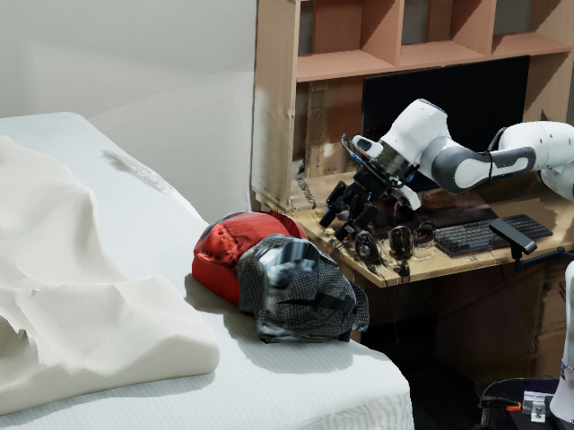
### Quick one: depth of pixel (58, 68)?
441 cm

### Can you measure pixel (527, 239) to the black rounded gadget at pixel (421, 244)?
66 cm

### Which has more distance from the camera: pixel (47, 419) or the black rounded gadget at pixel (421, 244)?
The black rounded gadget at pixel (421, 244)

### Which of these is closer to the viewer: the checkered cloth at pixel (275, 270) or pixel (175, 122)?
The checkered cloth at pixel (275, 270)

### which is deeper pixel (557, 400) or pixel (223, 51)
Pixel (223, 51)

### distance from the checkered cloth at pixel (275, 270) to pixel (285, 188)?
189 cm

